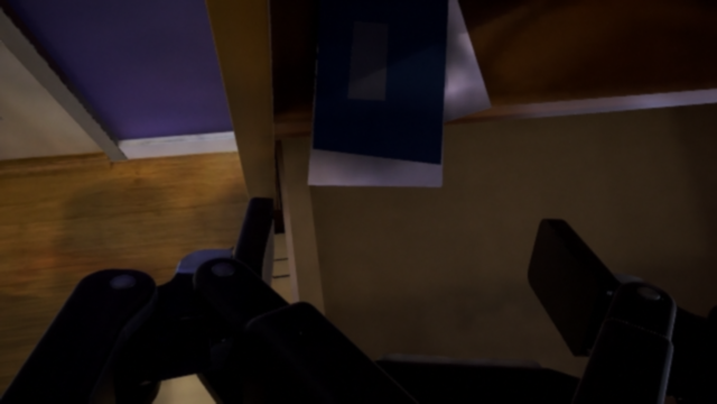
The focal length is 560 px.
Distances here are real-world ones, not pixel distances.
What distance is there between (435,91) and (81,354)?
171 millimetres

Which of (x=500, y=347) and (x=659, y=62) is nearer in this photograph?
(x=659, y=62)

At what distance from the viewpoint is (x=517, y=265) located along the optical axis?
0.344m

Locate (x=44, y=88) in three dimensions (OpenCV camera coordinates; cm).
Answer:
(-54.9, -19.9, 97.4)

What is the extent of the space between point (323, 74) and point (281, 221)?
0.477ft

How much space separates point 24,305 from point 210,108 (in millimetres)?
593

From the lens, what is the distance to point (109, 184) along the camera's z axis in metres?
1.294

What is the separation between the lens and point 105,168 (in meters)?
1.302

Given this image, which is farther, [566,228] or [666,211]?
[666,211]

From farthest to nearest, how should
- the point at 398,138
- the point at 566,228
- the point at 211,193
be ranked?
1. the point at 211,193
2. the point at 398,138
3. the point at 566,228

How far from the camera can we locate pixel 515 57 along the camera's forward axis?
0.786 ft

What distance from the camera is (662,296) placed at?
12.2cm

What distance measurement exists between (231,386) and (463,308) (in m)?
0.237

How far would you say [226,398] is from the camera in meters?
0.112

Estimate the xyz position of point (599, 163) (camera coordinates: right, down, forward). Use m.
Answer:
(0.160, -0.026, 0.369)

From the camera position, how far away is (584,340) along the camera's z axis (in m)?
0.135

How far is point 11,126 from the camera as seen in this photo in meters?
1.100
